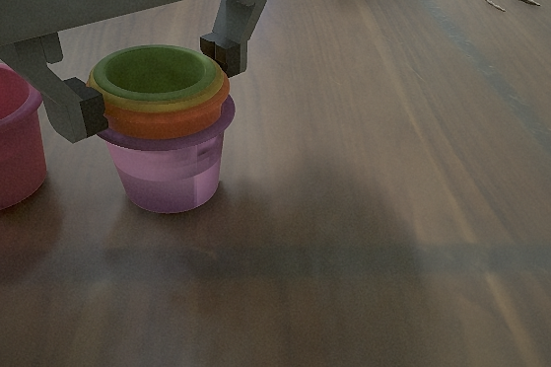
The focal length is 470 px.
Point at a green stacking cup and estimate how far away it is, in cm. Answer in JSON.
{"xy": [172, 75], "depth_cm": 22.3}
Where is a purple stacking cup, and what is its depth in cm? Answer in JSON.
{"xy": [171, 175], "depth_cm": 20.7}
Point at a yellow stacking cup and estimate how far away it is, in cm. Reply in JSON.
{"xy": [124, 102], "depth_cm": 18.2}
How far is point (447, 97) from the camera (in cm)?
35.0
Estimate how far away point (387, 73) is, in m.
0.369
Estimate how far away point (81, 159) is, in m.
0.250
